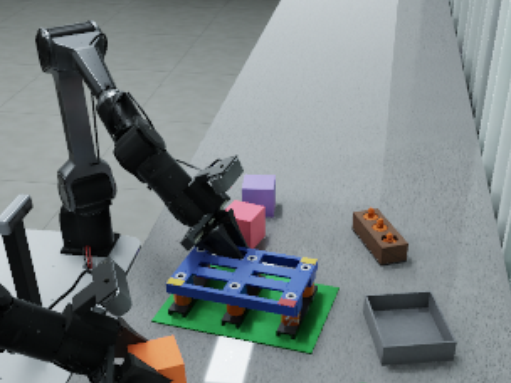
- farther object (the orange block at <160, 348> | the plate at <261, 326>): plate
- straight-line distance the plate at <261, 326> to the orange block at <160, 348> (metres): 0.23
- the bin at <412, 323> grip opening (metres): 0.11
